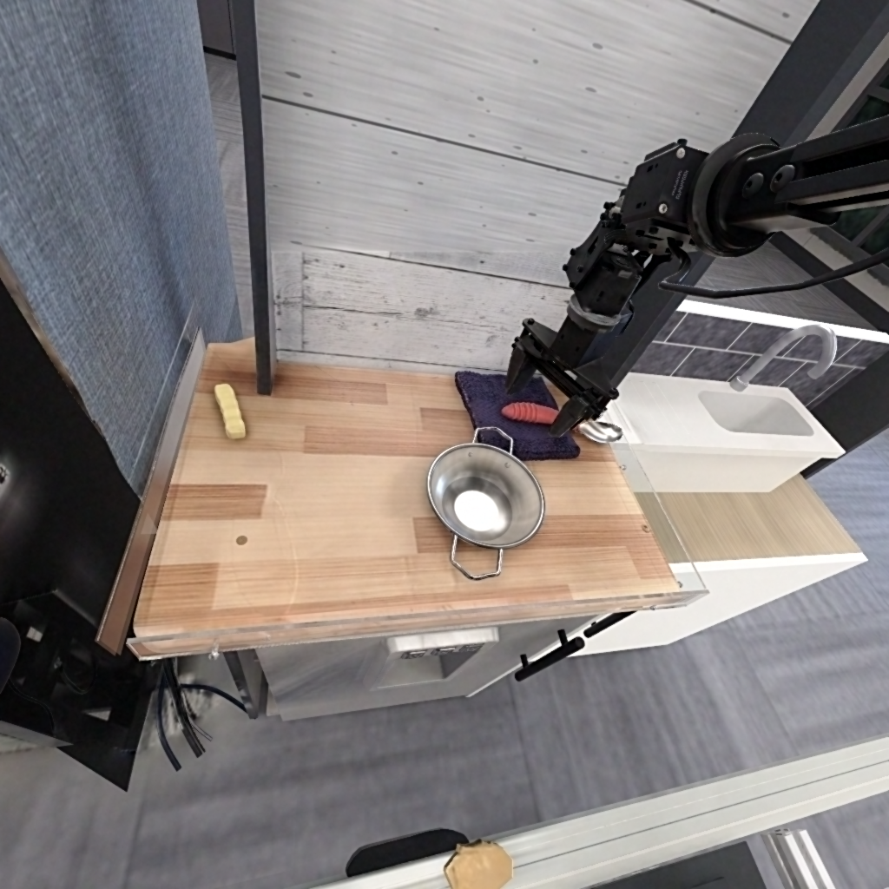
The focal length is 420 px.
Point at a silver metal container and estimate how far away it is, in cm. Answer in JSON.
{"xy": [483, 488], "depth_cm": 36.8}
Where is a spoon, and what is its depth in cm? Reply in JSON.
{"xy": [540, 416], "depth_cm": 41.5}
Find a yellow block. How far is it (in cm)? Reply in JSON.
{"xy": [222, 394], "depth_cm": 35.2}
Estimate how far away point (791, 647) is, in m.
1.058
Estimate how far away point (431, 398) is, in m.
0.427
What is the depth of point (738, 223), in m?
0.182
